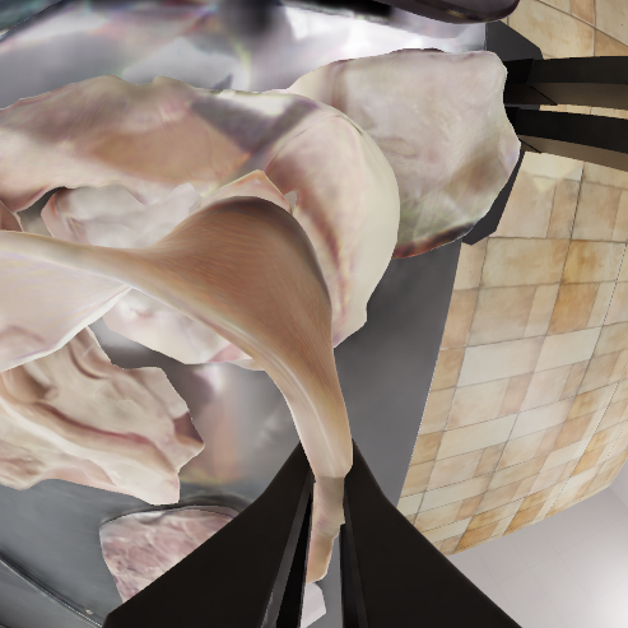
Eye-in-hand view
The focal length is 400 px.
the spot at 559,69 compared to the pale pork skin at 349,191, nearer: The pale pork skin at 349,191.
which nearer the spot at 114,488 vs the sharpening steel at 70,606: The spot at 114,488.
depth to the spot at 152,269: 6.9 centimetres.
depth of the spot at 357,319: 21.9 centimetres.
distance the sharpening steel at 70,606 to the pale pork skin at 349,191: 55.2 centimetres.
